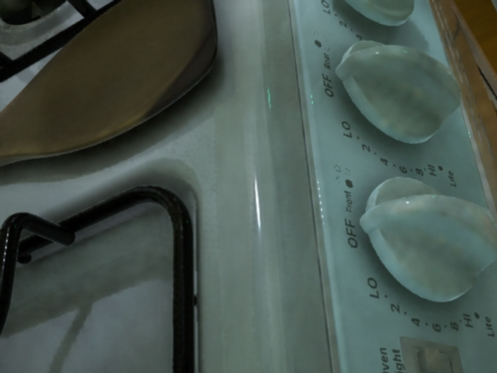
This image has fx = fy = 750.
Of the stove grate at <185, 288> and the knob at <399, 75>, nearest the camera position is the stove grate.
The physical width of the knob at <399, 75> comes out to 5.0 centimetres.
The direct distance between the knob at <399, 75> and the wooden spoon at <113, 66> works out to 12.0 centimetres.
